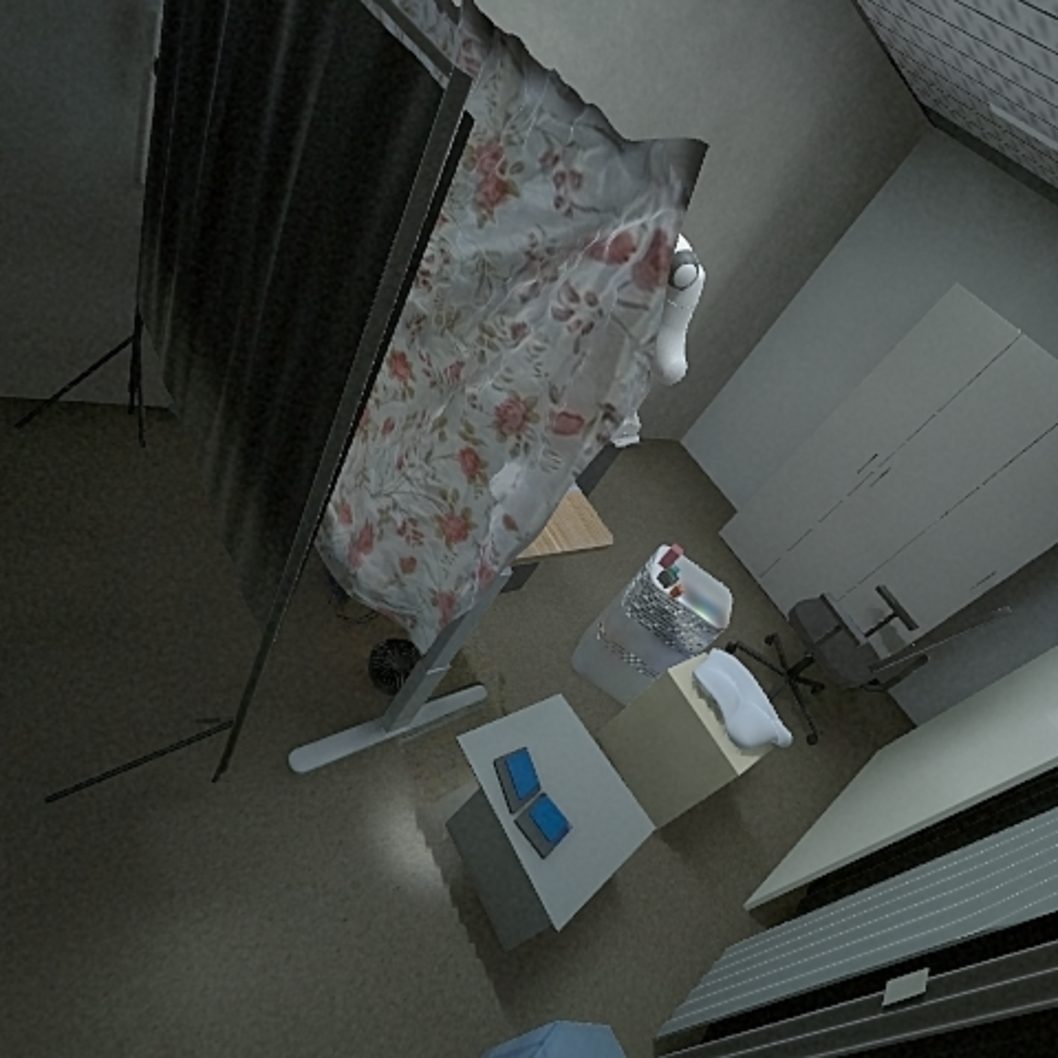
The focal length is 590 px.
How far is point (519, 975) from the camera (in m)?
1.602
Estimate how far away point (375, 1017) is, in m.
1.388
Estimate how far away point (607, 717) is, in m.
2.371
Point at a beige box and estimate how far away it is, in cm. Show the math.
Location: (721, 702)
Opposite edges: (656, 679), (725, 784)
Size in pixels = sqrt((725 - 656)^2 + (784 - 679)^2) = 126 px
Physical size: about 40.0 cm
Distance = focal length * physical size / size in pixels = 590 * 40.0 / 126 = 187.3 cm
